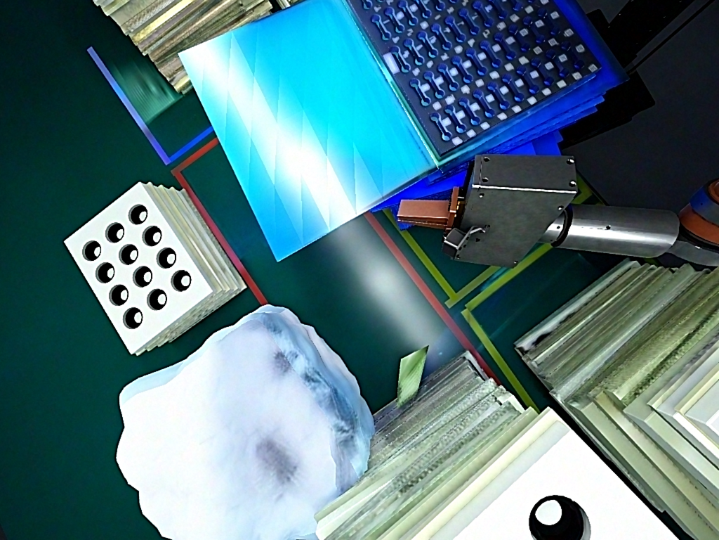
Which is farther from the spot the photo was taken from, pixel column 299, row 60 or pixel column 420, row 374?

pixel column 420, row 374

How far is the blue board at column 319, row 95 from me, looking through this camera (inches)? Leave out the unit.

14.2

In terms of distance to the camera, which is greater: pixel column 282, row 38 or pixel column 150, row 265?

pixel column 150, row 265

Distance of pixel column 348, row 184 from the lens (inches)? Leave out the unit.

13.8

From this vantage point, how far off is pixel column 699, row 475 (inches)? Leave out the unit.

11.1

What distance separates pixel column 439, row 35 from the camera (inches)? Leave out the unit.

14.1

